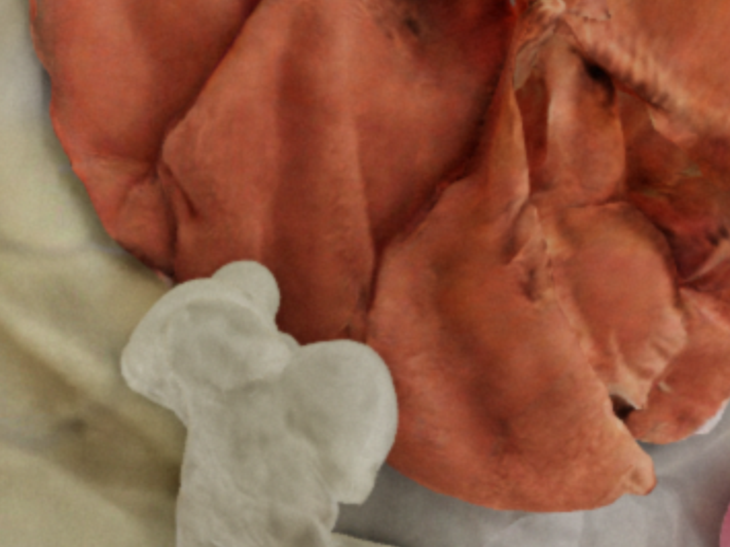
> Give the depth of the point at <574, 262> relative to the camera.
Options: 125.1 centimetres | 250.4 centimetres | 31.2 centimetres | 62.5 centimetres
31.2 centimetres
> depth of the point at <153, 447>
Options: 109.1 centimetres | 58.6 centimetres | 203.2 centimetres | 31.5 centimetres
31.5 centimetres
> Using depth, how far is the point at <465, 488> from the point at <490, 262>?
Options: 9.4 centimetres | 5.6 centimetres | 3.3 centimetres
9.4 centimetres
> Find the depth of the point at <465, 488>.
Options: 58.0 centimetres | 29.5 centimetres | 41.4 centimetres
29.5 centimetres
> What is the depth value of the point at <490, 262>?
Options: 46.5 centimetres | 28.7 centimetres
28.7 centimetres
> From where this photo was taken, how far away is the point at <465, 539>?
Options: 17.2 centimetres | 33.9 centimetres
33.9 centimetres
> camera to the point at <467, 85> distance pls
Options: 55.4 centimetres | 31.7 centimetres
31.7 centimetres
